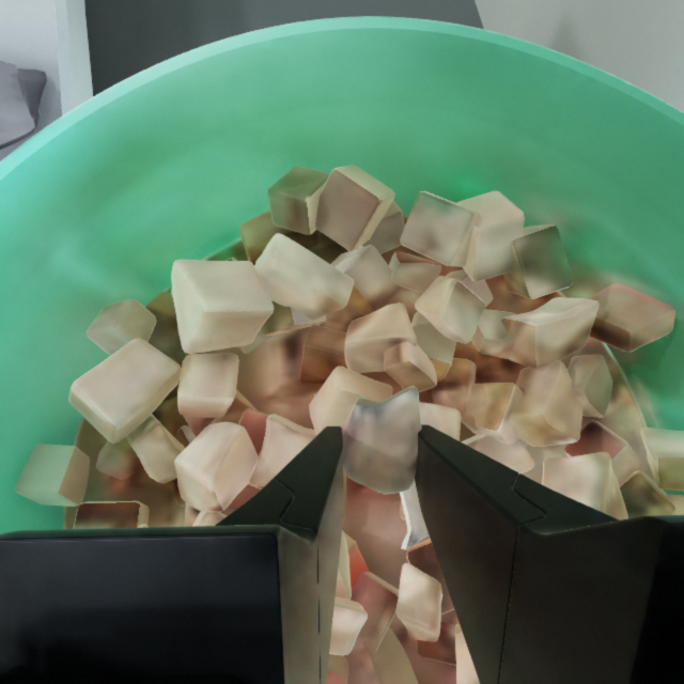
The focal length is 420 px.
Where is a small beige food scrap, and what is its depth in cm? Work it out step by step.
Location: (394, 449)
Opposite edges: (381, 401), (381, 492)
Size in the image = 492 - 401 = 91 px
Actual size ≈ 2.3 cm
Depth = focal length * actual size / size in the image = 420 * 2.3 / 91 = 10.6 cm
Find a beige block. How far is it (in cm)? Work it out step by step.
Location: (626, 314)
Opposite edges: (617, 348), (640, 291)
Size in the image = sqrt((640 - 617)^2 + (348 - 291)^2) = 61 px
Actual size ≈ 2.6 cm
Depth = focal length * actual size / size in the image = 420 * 2.6 / 61 = 17.9 cm
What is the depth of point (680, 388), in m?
0.177
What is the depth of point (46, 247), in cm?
13.8
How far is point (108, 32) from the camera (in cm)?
30.7
